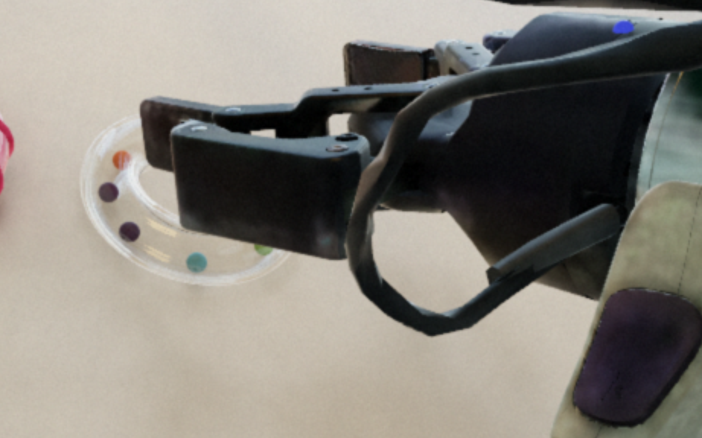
Query: How far away does the spot at x=49, y=248 sit from the point where this was shot? Tell me briefly.
Result: Looks like 429 millimeters.
Query: From where this photo was taken, how far away is the spot at x=57, y=101? Tell me briefly.
Result: 490 millimeters or so.
Query: Not the pixel distance, the real one: how far is the spot at x=690, y=231 from the spot at x=663, y=347? Tell me briefly.
Result: Around 25 millimeters.
Query: Checking: how far is the spot at x=93, y=23 from my camera right now? Tell me briefly.
Result: 537 millimeters, roughly.
Query: Is it more than 560 millimeters from the camera to the spot at x=46, y=368?
Result: No
Query: Checking: how far is the spot at x=690, y=231 from my camera right now? Tell me briefly.
Result: About 261 millimeters from the camera.
Query: What's the depth to the spot at x=663, y=347? Tell me briefly.
Result: Approximately 260 millimeters.
